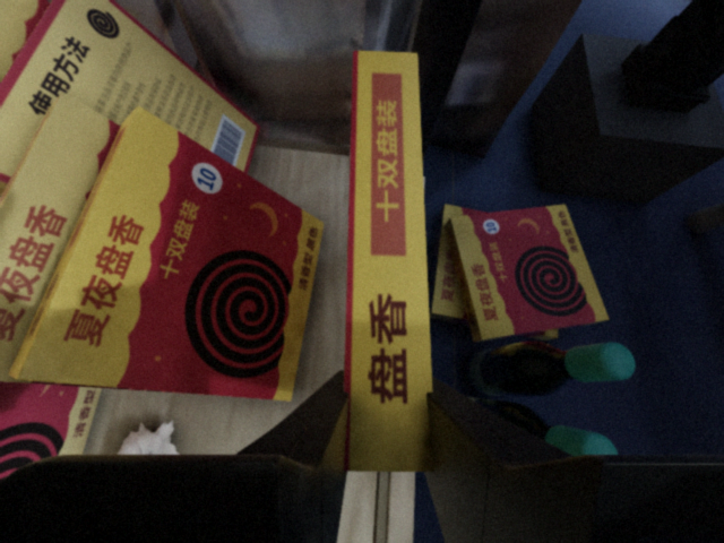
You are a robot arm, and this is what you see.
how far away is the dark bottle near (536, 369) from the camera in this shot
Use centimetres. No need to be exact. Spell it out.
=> twenty-four centimetres
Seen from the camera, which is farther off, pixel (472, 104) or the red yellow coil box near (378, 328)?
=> pixel (472, 104)
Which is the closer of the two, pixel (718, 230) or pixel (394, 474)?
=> pixel (394, 474)
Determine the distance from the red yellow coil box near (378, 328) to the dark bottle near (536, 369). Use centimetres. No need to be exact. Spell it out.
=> twenty centimetres
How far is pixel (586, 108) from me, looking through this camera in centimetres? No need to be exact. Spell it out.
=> thirty-six centimetres
